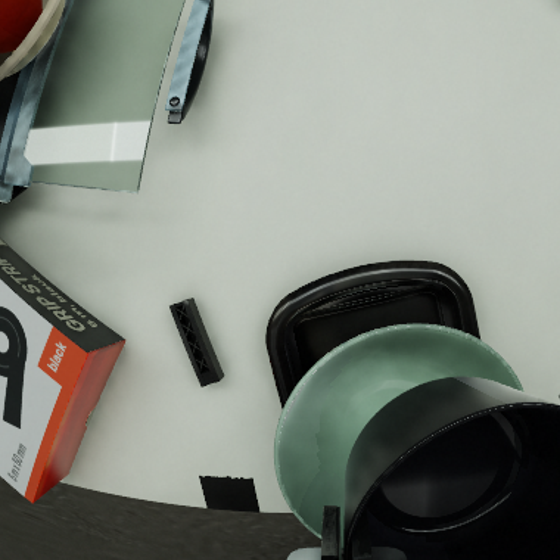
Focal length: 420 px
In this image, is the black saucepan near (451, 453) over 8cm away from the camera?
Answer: yes
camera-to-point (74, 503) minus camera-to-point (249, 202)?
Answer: 84.0cm
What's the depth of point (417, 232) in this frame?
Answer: 31.7cm
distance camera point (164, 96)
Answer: 33.2cm
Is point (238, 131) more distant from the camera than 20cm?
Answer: yes
